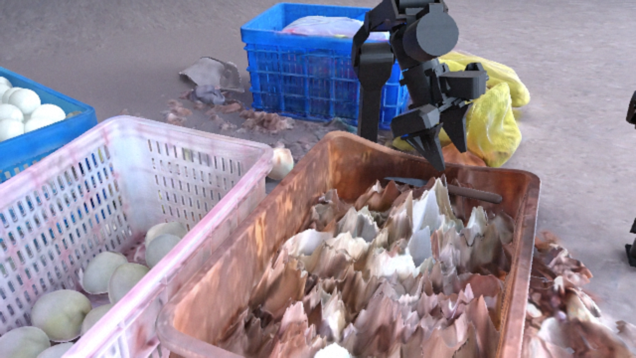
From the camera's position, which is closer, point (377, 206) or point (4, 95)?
point (377, 206)

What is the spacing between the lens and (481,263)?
700mm

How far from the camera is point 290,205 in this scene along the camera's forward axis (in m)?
0.781

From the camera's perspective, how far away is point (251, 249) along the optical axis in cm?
68.9

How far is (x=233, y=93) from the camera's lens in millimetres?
1776

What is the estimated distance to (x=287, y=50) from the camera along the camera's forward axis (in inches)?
58.84

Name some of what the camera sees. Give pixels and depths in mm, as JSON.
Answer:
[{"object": "peeled onion", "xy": [54, 311], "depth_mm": 805}, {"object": "pink basket", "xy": [144, 298], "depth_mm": 588}, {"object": "small knife", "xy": [461, 190], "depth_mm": 797}]

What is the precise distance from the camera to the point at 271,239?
2.431 ft

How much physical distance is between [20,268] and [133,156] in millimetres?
289

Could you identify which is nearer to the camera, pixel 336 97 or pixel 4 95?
pixel 4 95

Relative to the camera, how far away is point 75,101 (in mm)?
1050

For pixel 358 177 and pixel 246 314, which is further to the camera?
pixel 358 177

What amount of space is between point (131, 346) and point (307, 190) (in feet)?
1.206

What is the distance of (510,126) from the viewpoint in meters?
1.448

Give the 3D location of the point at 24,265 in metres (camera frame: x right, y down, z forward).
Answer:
(-0.489, 0.143, 0.812)

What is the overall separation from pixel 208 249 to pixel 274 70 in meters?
0.948

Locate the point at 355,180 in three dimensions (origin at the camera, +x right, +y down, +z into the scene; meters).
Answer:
(0.072, 0.003, 0.944)

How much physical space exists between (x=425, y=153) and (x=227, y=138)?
1.185 feet
